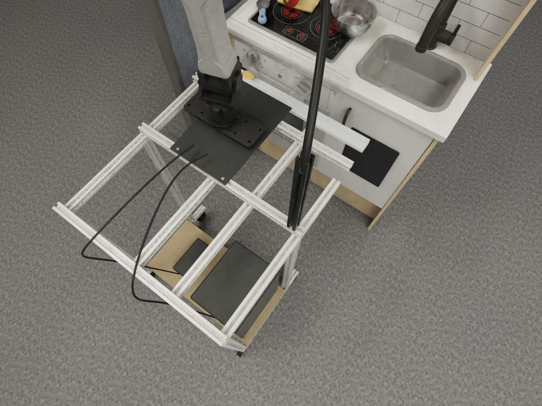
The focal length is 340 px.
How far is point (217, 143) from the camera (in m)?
0.776
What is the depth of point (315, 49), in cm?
89.2
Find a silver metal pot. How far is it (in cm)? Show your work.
Location: (356, 22)
Edges: (331, 16), (376, 16)
Apparent size = 376 - 331 = 45 px
Physical size ≈ 11.4 cm
Depth = focal length × physical size / apparent size = 340 × 11.4 / 45 = 86.1 cm
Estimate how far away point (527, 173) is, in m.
1.464
